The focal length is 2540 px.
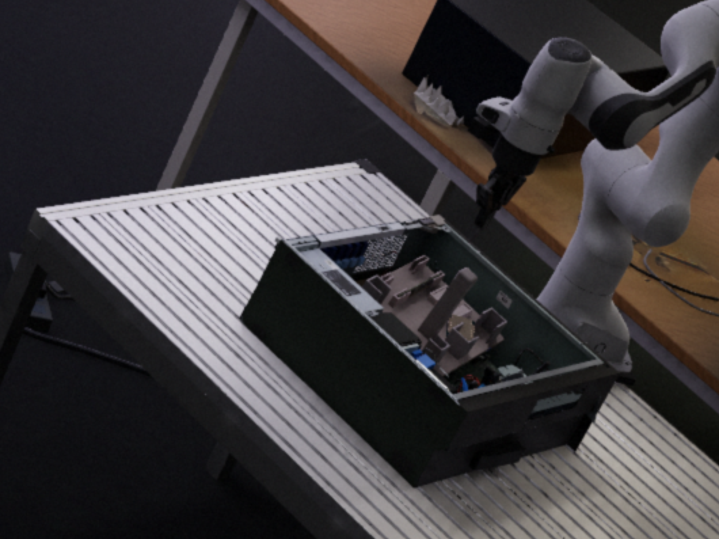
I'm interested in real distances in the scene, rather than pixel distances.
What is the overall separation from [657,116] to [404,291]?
545 millimetres

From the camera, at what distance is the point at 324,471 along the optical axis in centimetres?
396.8

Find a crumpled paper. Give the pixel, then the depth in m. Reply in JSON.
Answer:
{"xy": [449, 116], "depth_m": 5.160}

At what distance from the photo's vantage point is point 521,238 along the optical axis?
4981mm

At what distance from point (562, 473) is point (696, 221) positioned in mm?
1146

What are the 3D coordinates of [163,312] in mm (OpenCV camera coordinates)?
(-321, 71, 4161)

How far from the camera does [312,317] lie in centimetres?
413.1

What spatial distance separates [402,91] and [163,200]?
0.875 metres

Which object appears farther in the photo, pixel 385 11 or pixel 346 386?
pixel 385 11

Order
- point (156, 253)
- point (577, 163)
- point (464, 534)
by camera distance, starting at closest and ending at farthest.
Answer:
point (464, 534)
point (156, 253)
point (577, 163)

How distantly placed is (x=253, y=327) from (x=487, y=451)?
0.444 m

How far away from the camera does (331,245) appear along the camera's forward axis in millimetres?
4232

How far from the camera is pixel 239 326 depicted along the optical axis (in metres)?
4.224

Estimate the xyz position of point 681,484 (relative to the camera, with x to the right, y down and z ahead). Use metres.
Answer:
(0.557, 0.371, 4.397)

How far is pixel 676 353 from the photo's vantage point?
4.764 meters

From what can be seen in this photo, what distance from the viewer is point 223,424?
13.290 ft

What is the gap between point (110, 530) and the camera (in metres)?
4.953

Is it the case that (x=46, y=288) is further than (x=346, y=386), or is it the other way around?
(x=46, y=288)
